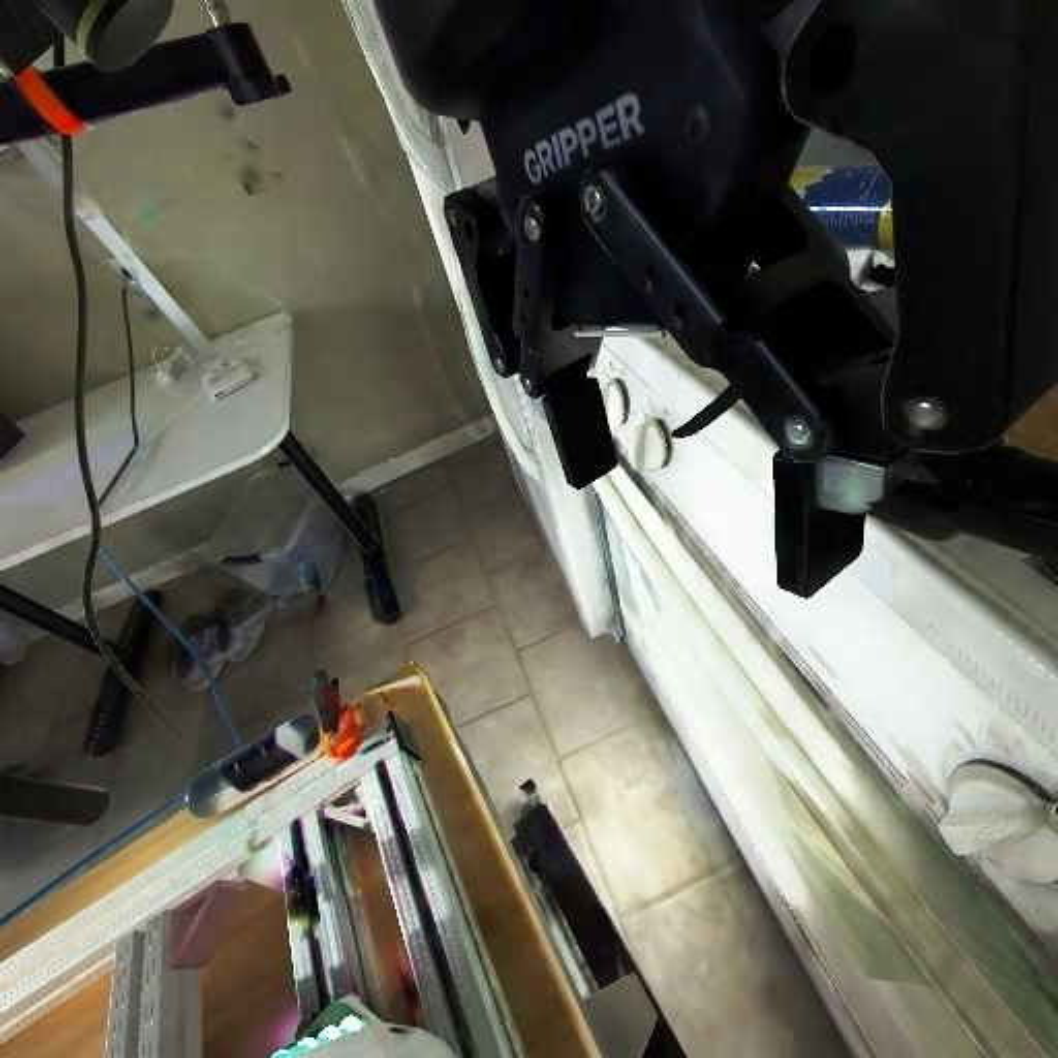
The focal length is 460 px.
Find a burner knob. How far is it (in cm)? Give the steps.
Pixel: (643, 449)
Endpoints: (650, 417), (650, 470)
Apparent size = 470 - 417 = 53 px
Real size ≈ 5.3 cm
Distance = focal length · real size / apparent size = 460 · 5.3 / 53 = 46.0 cm
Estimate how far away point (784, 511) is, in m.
0.096
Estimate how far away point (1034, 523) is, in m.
0.055
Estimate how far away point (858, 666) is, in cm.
29.0
